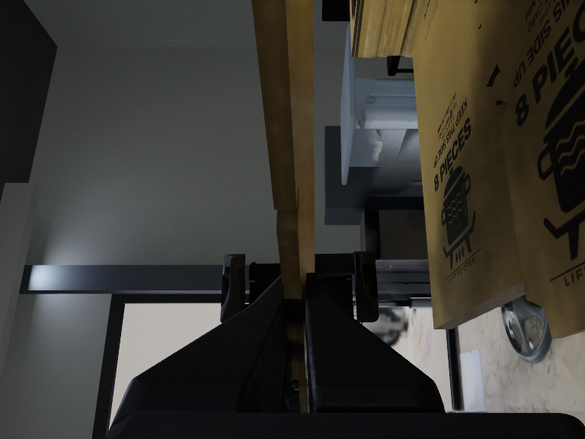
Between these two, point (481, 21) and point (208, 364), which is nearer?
point (208, 364)

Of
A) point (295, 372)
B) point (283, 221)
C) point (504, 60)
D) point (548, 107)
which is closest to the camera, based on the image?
point (283, 221)

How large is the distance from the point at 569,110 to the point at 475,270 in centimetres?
19.8

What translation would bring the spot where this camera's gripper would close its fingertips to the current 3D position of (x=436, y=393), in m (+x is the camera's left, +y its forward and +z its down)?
(-0.020, -0.077, 0.005)

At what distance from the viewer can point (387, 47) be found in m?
0.713

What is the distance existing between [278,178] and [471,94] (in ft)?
1.310

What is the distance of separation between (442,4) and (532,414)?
0.555 meters

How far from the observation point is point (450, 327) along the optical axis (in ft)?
1.843

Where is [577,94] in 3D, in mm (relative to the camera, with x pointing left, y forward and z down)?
(-147, 250, -65)

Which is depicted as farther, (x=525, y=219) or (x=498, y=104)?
(x=498, y=104)

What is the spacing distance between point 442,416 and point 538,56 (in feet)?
0.940

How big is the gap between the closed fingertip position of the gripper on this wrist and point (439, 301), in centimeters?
43.6

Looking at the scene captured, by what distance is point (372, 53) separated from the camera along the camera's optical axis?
0.726m

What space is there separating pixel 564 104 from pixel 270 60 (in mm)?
247

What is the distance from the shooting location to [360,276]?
1.321ft

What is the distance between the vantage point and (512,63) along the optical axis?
13.16 inches

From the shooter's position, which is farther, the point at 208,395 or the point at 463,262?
the point at 463,262

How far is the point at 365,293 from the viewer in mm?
421

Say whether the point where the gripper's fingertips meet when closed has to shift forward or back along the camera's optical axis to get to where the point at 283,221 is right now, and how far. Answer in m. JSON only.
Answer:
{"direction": "back", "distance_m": 0.052}

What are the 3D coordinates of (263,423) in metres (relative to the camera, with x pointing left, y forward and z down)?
(0.004, 0.072, 0.029)

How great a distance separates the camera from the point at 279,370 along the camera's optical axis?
134mm

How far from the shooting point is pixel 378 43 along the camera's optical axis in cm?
70.8

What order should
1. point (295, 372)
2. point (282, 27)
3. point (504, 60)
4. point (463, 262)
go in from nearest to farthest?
point (282, 27), point (295, 372), point (504, 60), point (463, 262)

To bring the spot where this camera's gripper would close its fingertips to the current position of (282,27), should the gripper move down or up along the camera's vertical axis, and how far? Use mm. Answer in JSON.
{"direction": "up", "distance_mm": 48}

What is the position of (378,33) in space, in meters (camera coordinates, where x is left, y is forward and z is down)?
(-0.121, 0.687, -0.258)

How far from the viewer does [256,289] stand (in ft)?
1.628
